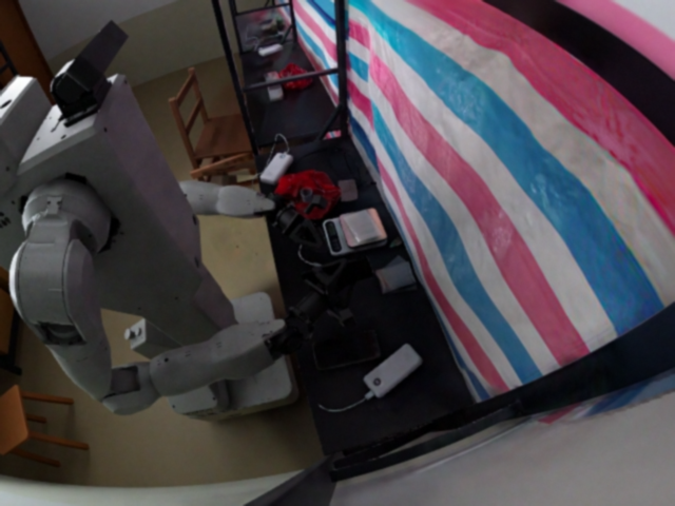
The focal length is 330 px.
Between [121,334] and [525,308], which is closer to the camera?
[525,308]

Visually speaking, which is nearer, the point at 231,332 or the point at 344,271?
the point at 231,332

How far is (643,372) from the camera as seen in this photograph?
0.216 m

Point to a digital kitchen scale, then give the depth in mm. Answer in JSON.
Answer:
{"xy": [339, 247], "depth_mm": 996}

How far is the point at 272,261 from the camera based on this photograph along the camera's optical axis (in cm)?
184.1

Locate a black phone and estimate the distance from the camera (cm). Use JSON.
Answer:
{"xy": [367, 348], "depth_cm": 83.2}

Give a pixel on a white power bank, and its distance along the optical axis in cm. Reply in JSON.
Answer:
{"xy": [378, 382], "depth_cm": 76.4}

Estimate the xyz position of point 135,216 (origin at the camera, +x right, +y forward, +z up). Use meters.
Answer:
(-0.327, 0.465, 0.059)

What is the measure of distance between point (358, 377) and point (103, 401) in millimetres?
632

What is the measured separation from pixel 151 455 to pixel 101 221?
1483 mm

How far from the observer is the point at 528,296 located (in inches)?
16.75

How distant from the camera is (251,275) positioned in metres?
1.798

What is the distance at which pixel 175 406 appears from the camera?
1086 mm

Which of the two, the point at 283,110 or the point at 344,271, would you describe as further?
the point at 283,110

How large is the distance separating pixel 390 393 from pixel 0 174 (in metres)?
0.912

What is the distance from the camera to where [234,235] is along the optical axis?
1.952m

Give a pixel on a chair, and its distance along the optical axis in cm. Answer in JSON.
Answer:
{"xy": [231, 132], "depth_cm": 177.1}

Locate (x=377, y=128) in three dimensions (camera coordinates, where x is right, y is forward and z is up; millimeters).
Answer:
(108, 857, 342)

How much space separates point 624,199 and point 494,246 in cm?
25.6

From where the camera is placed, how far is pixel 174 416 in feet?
4.521

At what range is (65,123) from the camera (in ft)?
1.078
